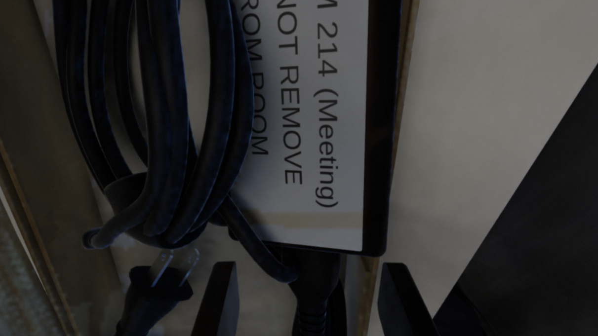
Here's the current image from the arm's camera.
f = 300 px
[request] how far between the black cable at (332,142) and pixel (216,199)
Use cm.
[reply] 3.1 cm.
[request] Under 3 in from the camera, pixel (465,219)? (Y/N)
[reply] N.
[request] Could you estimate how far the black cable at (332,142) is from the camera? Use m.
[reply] 0.074 m.
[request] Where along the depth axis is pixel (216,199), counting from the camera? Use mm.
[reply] 64 mm.
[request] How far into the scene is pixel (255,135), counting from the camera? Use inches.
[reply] 3.1 in.
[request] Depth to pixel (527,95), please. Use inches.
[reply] 5.2 in.
